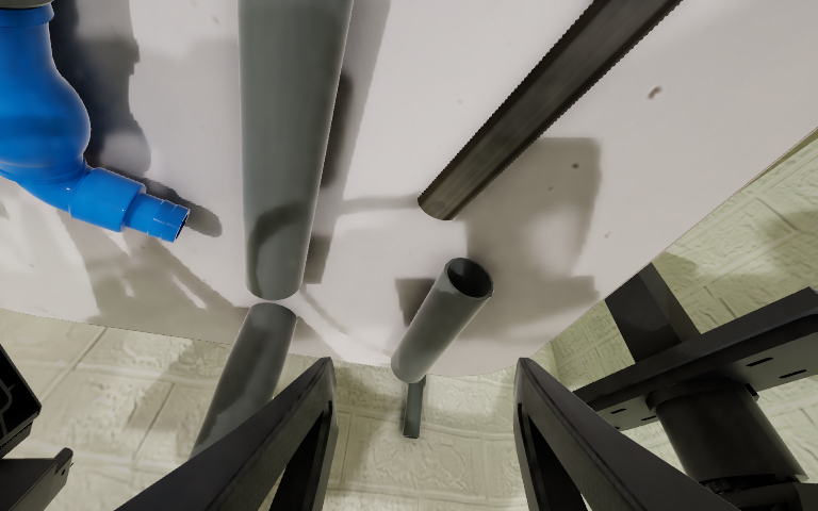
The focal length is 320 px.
1. Which is in closer range of the fingertips, the surface at (526,96) or the surface at (92,230)?
(1) the surface at (92,230)
(2) the surface at (526,96)
(2)
2. Could you work out how far sideways the hand has to go to line up with the saw blade?
(1) 4.0 centimetres to the right
(2) 4.0 centimetres to the left
(1)
3. With 20 centimetres more along my pointing direction, would I still be short of the short grey pipe near (469,289)?
(1) No
(2) Yes
(1)
4. What is the lateral distance, with direction, from the gripper tips to the short grey pipe near (469,289)?
(1) 2.7 centimetres to the left
(2) 2.7 centimetres to the right
(2)
5. tcp to the saw blade along the approach axis, how far
(1) 1.1 centimetres
(2) 2.2 centimetres
(3) 4.7 centimetres
(3)
6. What's the remaining forward stroke to the surface at (476,454)?
(1) 21.2 centimetres
(2) 9.7 centimetres
(1)
7. Horizontal alignment with the surface at (476,454) requires moving which way, left or right?
(1) left
(2) right
(2)
